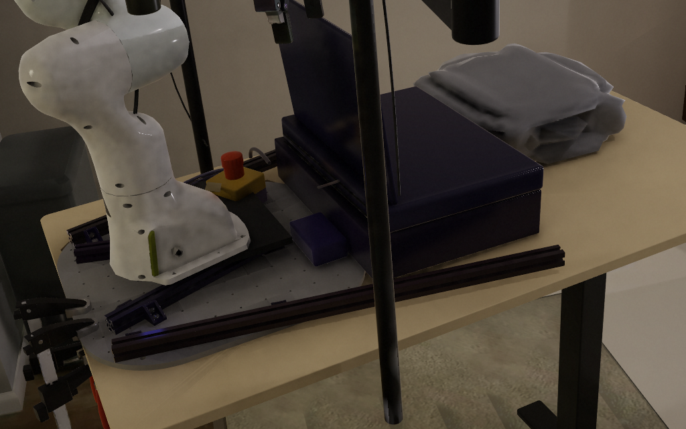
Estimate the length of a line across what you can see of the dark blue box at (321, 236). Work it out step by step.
Real size ≈ 6.6 cm
Opposite edges: (303, 251), (334, 226)
Size in the image = √((334 - 303)² + (251 - 226)²) = 40 px
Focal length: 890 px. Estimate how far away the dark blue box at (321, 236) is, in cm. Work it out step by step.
Distance = focal length · real size / size in the image = 890 · 6.6 / 40 = 146.8 cm
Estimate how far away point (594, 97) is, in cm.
167.7
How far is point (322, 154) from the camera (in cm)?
148.8
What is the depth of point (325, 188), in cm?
146.8
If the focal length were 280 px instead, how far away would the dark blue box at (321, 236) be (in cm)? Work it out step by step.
Distance = focal length · real size / size in the image = 280 · 6.6 / 40 = 46.2 cm
